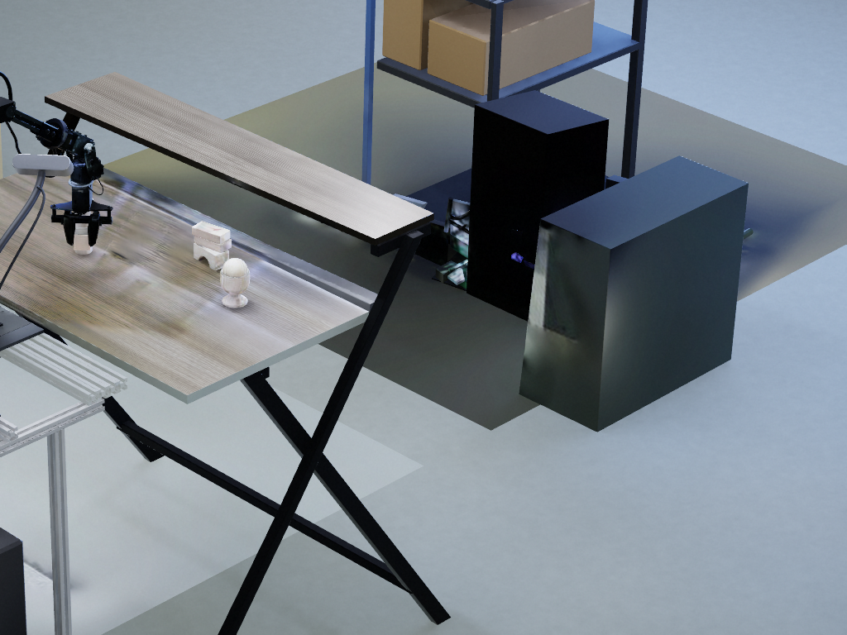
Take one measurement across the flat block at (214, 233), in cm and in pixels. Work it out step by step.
True span ≈ 6.5 cm
Endpoints: (192, 226), (228, 238)
Apparent span = √((228 − 192)² + (238 − 226)²) = 38 px
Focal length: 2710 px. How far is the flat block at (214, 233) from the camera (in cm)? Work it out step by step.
Depth = focal length × true span / apparent span = 2710 × 6.5 / 38 = 463.6 cm
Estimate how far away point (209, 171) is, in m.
4.60
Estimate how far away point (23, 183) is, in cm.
481.5
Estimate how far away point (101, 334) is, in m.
4.33
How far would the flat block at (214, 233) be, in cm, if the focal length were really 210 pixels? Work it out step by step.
Depth = focal length × true span / apparent span = 210 × 6.5 / 38 = 35.9 cm
